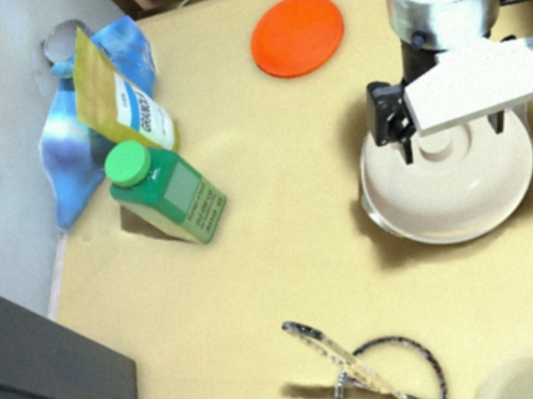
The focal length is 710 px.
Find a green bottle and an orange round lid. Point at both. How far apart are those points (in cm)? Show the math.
Green bottle: at (160, 204), depth ~ 90.7 cm
Orange round lid: at (283, 54), depth ~ 113.1 cm
Difference in the image plane ~ 26.3 cm
Depth difference = 113.1 - 90.7 = 22.4 cm
Straight-line distance = sqrt(difference in the image plane**2 + depth difference**2) = sqrt(26.3**2 + 22.4**2) = 34.5 cm
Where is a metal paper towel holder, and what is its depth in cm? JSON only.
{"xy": [307, 332], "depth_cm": 58.5}
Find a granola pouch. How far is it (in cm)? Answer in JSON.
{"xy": [117, 121], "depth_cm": 99.6}
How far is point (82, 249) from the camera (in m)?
1.101
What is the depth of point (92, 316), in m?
1.038
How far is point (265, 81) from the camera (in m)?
1.130
